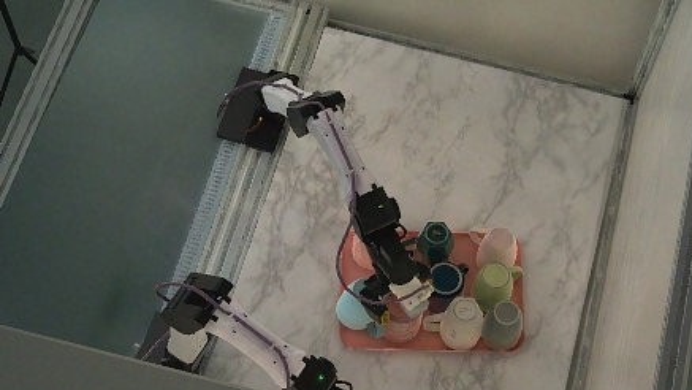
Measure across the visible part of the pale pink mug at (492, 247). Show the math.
Physical size ≈ 8.0 cm
Edges: (478, 248), (515, 246)
Apparent size = √((515 - 478)² + (248 - 246)²) = 37 px
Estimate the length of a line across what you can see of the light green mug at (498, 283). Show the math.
Physical size ≈ 7.5 cm
Edges: (478, 274), (511, 290)
Apparent size = √((511 - 478)² + (290 - 274)²) = 37 px
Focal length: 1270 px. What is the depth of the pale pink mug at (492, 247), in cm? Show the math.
Distance from the camera = focal length · physical size / apparent size = 1270 · 8.0 / 37 = 274.6 cm
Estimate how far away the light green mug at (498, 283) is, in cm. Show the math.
Distance from the camera = focal length · physical size / apparent size = 1270 · 7.5 / 37 = 257.4 cm
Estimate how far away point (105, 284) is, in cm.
260.8
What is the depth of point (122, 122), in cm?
278.0
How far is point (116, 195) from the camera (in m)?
2.700
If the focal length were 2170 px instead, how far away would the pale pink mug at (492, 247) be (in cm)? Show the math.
Distance from the camera = focal length · physical size / apparent size = 2170 · 8.0 / 37 = 469.2 cm
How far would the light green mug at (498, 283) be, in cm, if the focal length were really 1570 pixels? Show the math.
Distance from the camera = focal length · physical size / apparent size = 1570 · 7.5 / 37 = 318.2 cm
